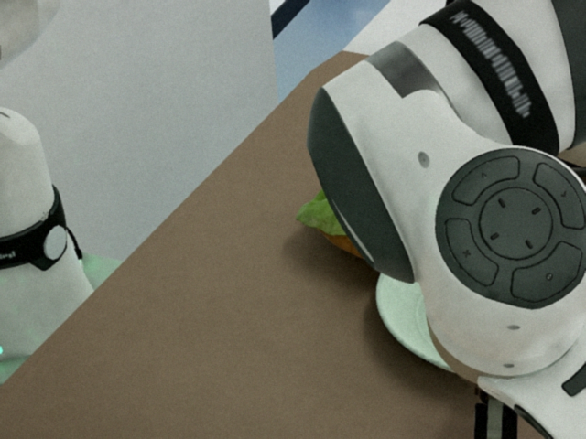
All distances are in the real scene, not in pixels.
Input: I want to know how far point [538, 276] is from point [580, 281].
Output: 0.9 inches
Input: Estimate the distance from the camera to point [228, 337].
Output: 36.7 inches
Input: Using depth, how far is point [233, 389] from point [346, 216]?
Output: 14.6 inches
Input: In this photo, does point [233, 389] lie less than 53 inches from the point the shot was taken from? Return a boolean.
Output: true
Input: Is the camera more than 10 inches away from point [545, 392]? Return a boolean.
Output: true
